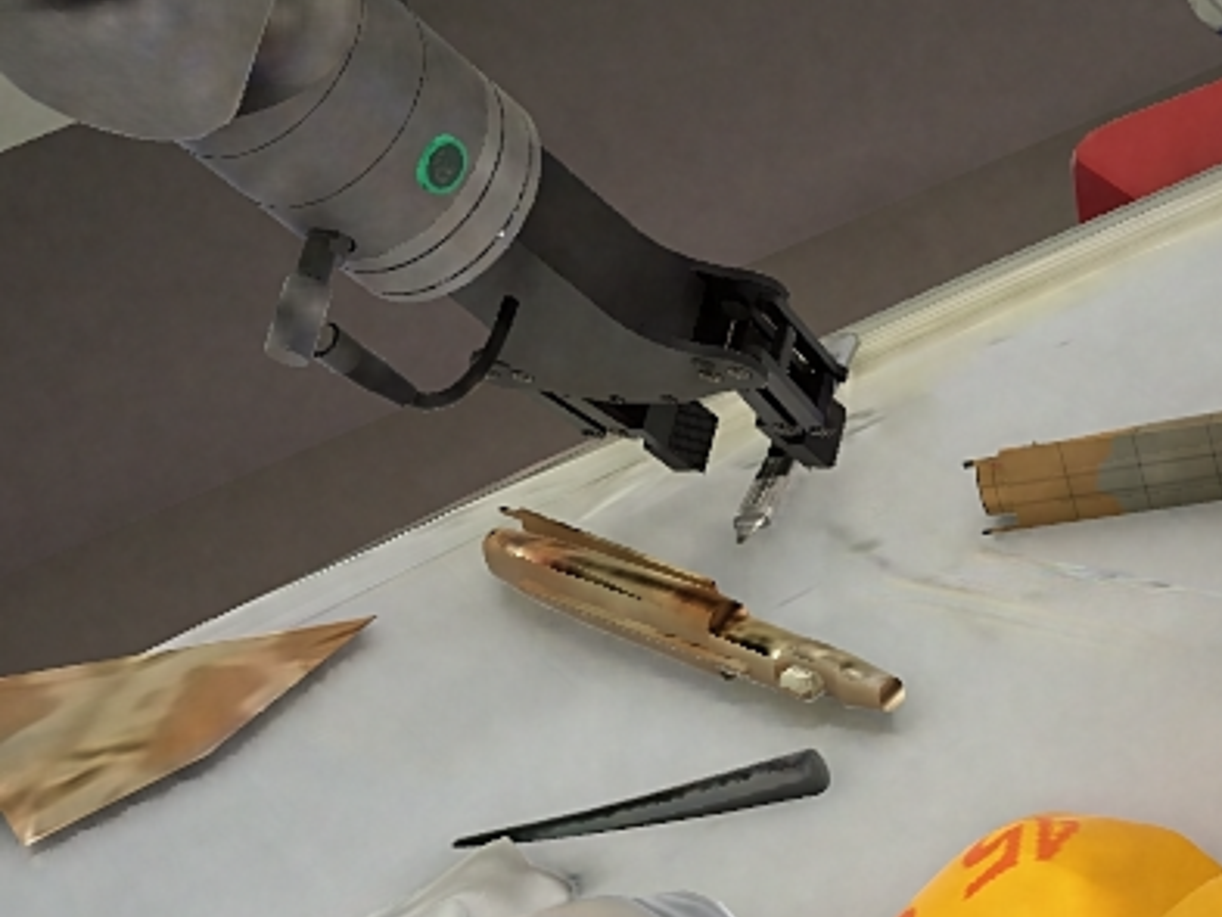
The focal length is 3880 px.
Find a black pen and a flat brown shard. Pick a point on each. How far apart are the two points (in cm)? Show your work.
Black pen: pixel (626, 815), depth ≈ 89.9 cm
Flat brown shard: pixel (147, 697), depth ≈ 101.8 cm
Offset across the image ≈ 13.2 cm
Depth offset = 101.8 − 89.9 = 11.9 cm
Distance = √(offset across the image² + depth offset²) = √(13.2² + 11.9²) = 17.8 cm
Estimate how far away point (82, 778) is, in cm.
98.5
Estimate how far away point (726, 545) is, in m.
1.03
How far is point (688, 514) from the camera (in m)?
1.05
